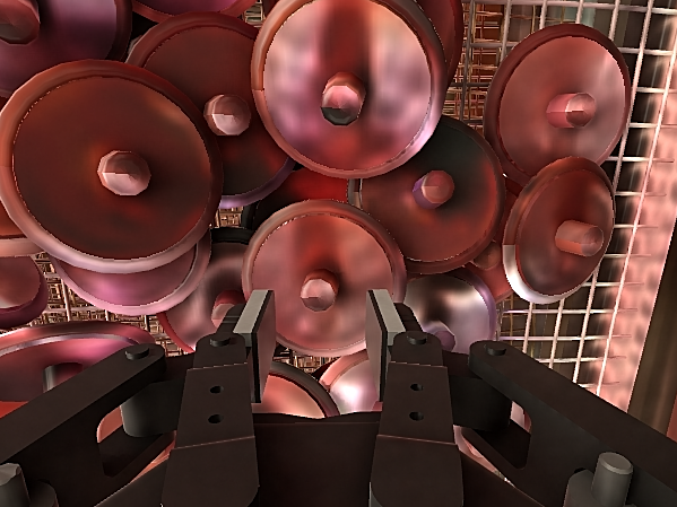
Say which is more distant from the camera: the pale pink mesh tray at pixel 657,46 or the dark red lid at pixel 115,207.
pale pink mesh tray
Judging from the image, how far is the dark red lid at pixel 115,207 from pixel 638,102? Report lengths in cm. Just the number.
23.7
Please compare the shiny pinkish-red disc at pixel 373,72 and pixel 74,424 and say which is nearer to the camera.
pixel 74,424
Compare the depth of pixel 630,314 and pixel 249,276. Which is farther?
pixel 630,314
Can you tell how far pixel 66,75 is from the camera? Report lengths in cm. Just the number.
14.0
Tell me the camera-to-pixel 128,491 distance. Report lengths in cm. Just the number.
6.6
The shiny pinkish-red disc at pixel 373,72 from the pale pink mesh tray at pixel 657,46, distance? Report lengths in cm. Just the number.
14.7
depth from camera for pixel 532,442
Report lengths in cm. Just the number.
9.0
